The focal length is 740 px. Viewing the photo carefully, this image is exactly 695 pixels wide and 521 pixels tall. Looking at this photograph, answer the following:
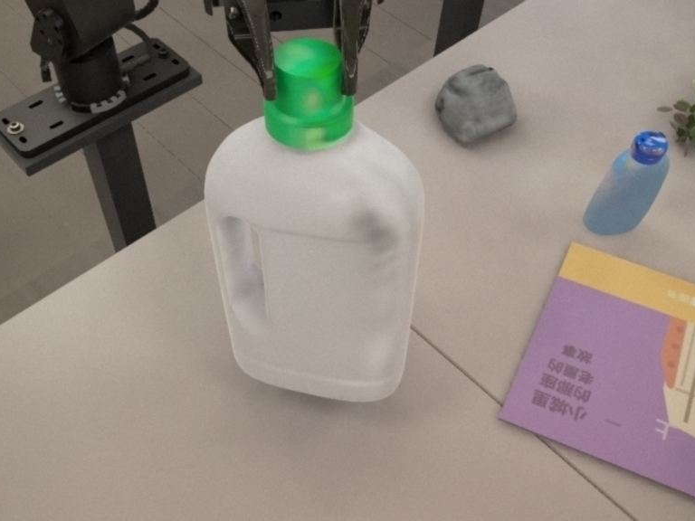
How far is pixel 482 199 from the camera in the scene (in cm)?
70.7

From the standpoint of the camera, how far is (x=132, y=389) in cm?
56.7

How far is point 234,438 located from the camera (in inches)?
21.59

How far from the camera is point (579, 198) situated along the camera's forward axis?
2.342ft

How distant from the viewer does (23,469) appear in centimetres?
52.4

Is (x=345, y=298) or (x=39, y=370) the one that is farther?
(x=39, y=370)

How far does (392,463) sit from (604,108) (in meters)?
0.460

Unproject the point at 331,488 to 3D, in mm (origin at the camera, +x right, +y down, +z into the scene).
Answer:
(-11, 163, 530)

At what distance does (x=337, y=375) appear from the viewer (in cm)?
49.2

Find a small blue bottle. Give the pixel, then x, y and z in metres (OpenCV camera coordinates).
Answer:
(631, 180), at (0.233, -0.066, 0.625)

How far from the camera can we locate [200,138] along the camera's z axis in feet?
5.811

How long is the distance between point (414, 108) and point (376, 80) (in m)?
1.191

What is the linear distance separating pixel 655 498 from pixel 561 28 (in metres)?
0.552

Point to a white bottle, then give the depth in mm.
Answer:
[317,252], 407 mm

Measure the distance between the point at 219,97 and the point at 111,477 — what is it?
1.464 meters

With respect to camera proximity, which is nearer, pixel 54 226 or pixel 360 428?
pixel 360 428

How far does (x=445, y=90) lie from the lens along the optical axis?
2.476 feet

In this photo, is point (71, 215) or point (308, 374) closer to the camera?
point (308, 374)

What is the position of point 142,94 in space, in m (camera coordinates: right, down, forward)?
(-0.210, -0.171, 0.753)
